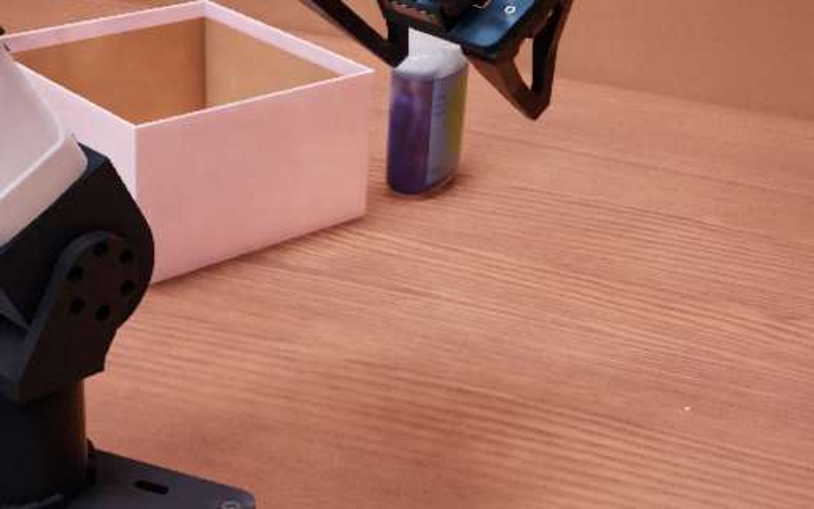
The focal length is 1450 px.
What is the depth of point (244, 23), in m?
1.021
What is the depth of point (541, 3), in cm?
65.1
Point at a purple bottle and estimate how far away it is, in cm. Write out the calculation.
Pixel: (439, 121)
Endpoints: (422, 193), (431, 47)
Size in pixels = sqrt((431 - 422)^2 + (193 - 47)^2) = 146 px
Real size ≈ 10.3 cm
Depth = focal length * real size / size in pixels = 1450 * 10.3 / 146 = 102.3 cm
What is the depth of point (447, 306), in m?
0.872
